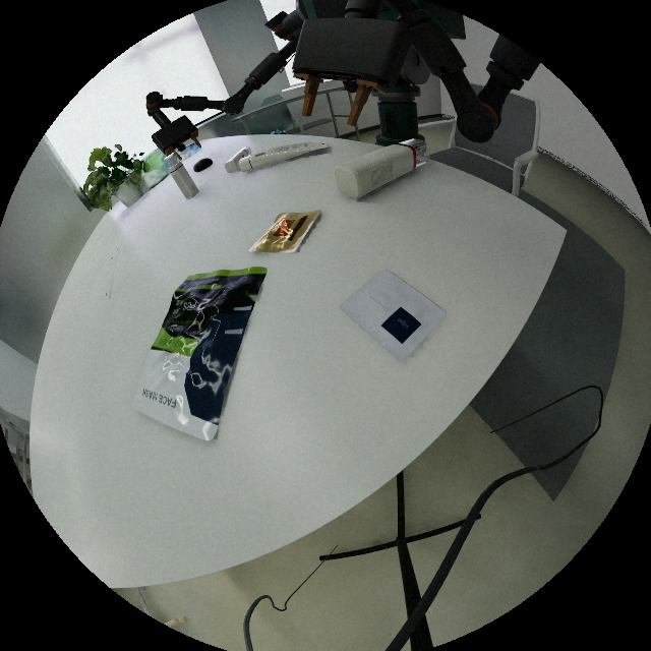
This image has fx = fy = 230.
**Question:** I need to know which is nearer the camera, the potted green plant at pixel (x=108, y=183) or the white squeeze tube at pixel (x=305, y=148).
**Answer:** the white squeeze tube

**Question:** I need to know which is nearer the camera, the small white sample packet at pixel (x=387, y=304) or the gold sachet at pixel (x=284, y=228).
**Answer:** the small white sample packet

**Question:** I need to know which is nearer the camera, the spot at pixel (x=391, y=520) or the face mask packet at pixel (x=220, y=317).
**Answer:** the face mask packet at pixel (x=220, y=317)

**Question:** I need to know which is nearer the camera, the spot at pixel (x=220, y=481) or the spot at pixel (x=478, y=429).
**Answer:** the spot at pixel (x=220, y=481)

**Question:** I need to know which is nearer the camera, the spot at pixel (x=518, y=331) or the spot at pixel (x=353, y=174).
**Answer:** the spot at pixel (x=518, y=331)

